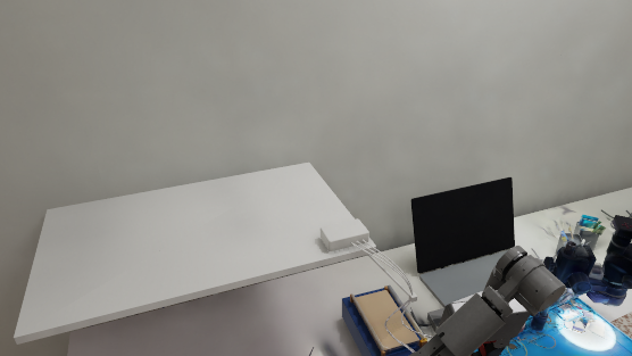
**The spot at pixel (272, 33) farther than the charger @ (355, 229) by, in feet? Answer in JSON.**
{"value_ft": 0.6}

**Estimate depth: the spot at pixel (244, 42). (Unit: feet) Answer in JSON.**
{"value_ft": 4.5}

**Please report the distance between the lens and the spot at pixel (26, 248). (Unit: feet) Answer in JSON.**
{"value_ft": 4.6}

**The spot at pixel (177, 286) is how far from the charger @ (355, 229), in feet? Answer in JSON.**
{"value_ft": 1.5}

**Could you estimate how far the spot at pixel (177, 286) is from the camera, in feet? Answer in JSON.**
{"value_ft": 3.5}

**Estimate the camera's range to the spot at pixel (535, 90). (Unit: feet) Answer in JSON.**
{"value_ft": 5.9}

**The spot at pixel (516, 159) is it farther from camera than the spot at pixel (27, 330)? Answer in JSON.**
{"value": true}

